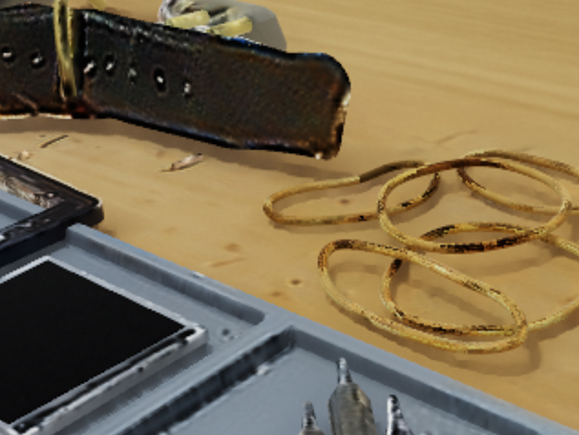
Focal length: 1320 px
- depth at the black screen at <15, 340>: 7 inches
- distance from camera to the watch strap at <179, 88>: 10 inches
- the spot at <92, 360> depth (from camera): 7 inches
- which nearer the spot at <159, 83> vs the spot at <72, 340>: The spot at <72, 340>
